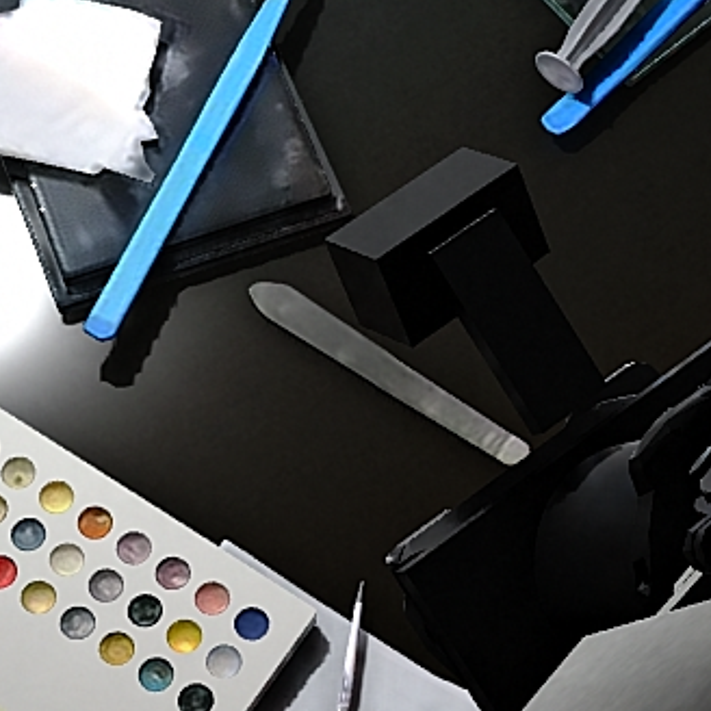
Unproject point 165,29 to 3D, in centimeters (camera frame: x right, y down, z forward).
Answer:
(-6.0, -10.3, 87.9)

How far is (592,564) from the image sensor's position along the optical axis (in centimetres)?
60.6

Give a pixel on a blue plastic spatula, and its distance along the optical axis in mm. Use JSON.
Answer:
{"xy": [124, 274], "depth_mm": 844}

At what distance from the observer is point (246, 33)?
87.7 cm

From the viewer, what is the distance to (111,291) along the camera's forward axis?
0.842 m

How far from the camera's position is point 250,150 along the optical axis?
865 millimetres

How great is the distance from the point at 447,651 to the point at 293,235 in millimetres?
258

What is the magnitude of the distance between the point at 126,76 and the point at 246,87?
3.7cm

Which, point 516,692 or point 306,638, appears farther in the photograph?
point 306,638

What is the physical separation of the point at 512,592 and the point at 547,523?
18 mm

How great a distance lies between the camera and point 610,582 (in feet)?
1.964

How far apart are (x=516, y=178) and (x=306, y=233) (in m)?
0.239

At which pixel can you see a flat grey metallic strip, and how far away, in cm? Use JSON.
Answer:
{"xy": [428, 397], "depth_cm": 84.8}

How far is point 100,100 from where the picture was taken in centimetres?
86.4

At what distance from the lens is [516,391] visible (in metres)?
0.623

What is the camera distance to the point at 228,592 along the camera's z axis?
2.670 feet

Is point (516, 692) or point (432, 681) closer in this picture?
point (516, 692)

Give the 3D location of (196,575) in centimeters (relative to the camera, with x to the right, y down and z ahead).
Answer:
(-4.7, 6.5, 81.5)
